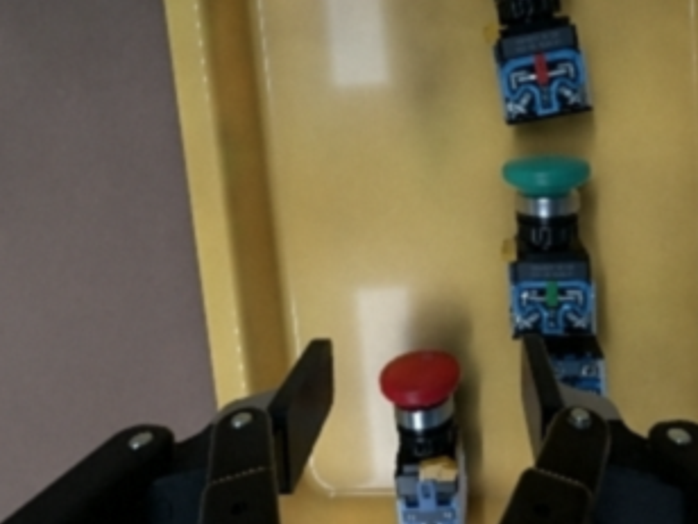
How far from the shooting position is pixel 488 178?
21.7 centimetres

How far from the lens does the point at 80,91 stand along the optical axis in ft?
0.89

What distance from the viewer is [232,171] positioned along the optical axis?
9.04 inches

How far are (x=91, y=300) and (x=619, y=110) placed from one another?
0.975 ft

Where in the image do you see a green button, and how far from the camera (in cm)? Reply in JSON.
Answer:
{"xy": [556, 259], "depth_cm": 18.9}

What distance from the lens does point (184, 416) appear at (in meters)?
0.31

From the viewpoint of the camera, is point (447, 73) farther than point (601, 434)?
Yes

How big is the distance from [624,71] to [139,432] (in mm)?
214

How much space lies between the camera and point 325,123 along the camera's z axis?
0.23 metres

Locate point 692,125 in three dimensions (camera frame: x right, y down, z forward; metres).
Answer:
(0.159, -0.061, 0.180)

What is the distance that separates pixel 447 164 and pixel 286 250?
0.312 feet

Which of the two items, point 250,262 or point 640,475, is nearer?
point 640,475

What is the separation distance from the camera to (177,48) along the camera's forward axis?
8.36 inches

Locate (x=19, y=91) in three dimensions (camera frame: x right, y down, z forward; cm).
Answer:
(-16.9, -9.6, 28.1)

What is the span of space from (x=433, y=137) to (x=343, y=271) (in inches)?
3.28

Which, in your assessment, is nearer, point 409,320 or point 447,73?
point 447,73

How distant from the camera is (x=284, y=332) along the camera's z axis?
27.1 centimetres

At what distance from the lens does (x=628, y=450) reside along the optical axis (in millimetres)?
99
